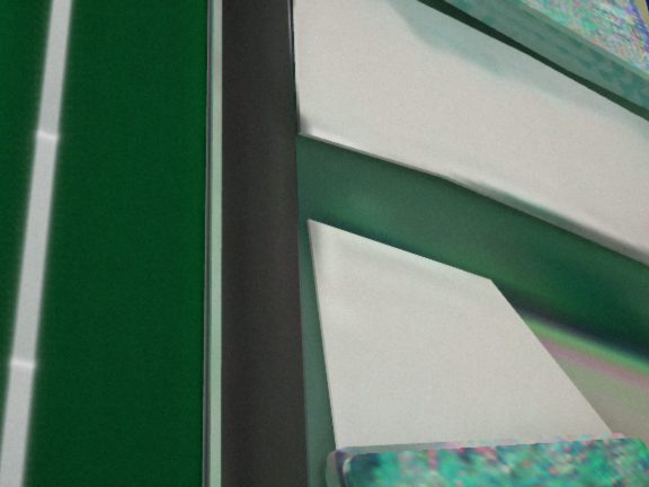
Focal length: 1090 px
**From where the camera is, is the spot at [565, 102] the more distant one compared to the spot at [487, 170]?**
yes

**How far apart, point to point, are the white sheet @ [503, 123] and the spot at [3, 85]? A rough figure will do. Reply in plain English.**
Measured in 3D, the distance from the white sheet @ [503, 123] to the spot at [3, 85] is 11 inches.

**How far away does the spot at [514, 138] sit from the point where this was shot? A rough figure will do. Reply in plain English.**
The camera sees the spot at [514, 138] at a depth of 23 inches.

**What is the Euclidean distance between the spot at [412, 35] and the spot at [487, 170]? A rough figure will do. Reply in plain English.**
The vector from the spot at [412, 35] to the spot at [487, 170] has a length of 3 inches.

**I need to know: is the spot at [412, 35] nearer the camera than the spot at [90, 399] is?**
no

